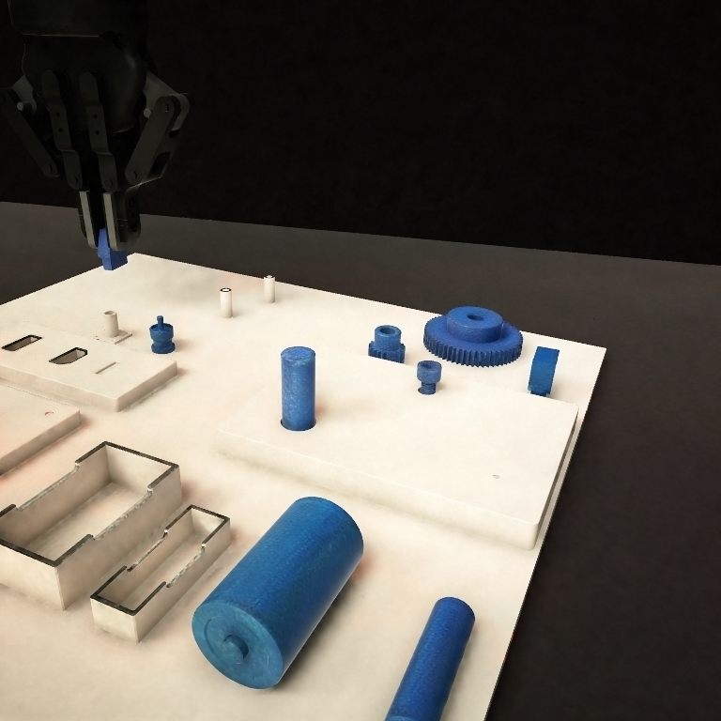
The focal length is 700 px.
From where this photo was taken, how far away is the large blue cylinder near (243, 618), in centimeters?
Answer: 20.4
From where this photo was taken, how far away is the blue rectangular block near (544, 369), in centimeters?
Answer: 37.5
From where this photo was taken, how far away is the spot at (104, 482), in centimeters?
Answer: 30.2
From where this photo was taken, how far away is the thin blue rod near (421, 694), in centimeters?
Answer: 20.1
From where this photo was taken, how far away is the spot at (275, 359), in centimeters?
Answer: 42.2
